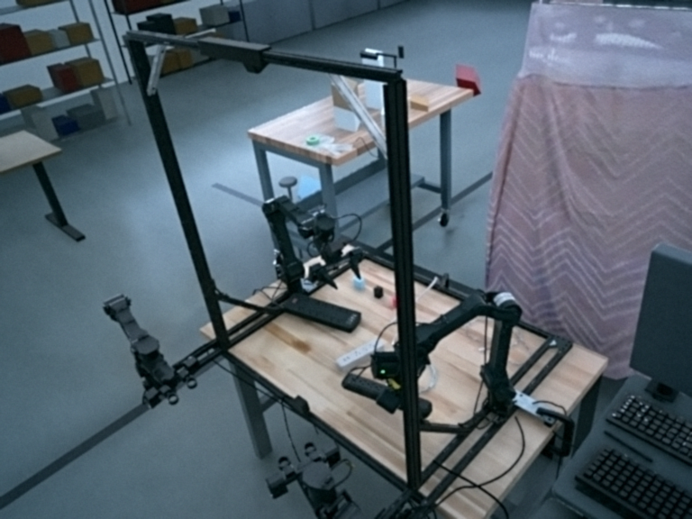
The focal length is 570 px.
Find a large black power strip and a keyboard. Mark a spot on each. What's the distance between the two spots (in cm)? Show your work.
Large black power strip: pixel (351, 320), depth ≈ 206.3 cm
Keyboard: pixel (654, 495), depth ≈ 119.3 cm
Offset across the image ≈ 68.1 cm
Depth offset = 206.3 − 119.3 = 87.0 cm
Total distance = √(offset across the image² + depth offset²) = √(68.1² + 87.0²) = 110.5 cm
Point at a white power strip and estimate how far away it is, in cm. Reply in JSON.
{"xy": [341, 364], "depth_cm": 187.6}
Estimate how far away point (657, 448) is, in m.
1.312
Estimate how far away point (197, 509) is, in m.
2.378
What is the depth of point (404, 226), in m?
1.056
